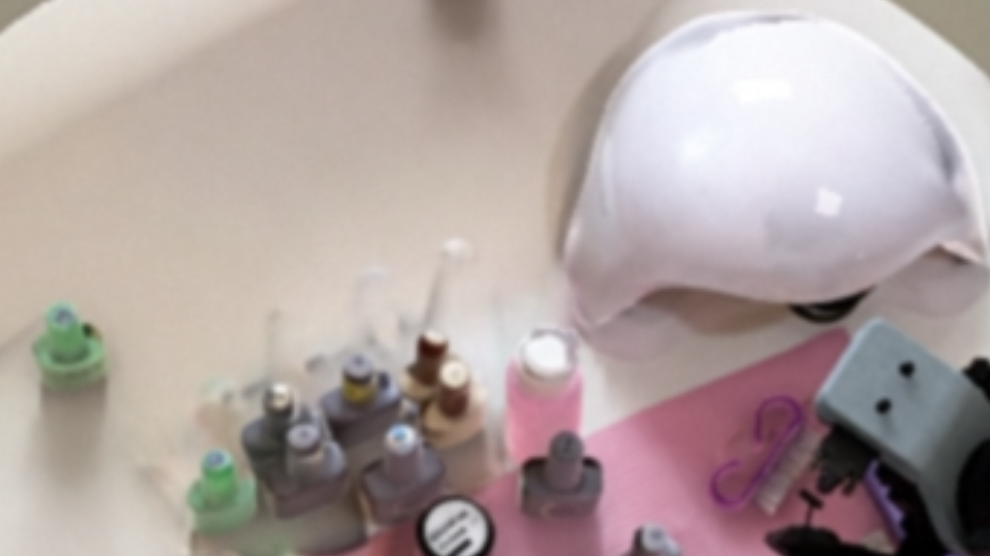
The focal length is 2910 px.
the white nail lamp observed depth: 1.36 metres
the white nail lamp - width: 0.18 metres
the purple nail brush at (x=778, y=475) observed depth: 1.39 metres
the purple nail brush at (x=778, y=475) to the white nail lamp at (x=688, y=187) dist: 0.15 metres
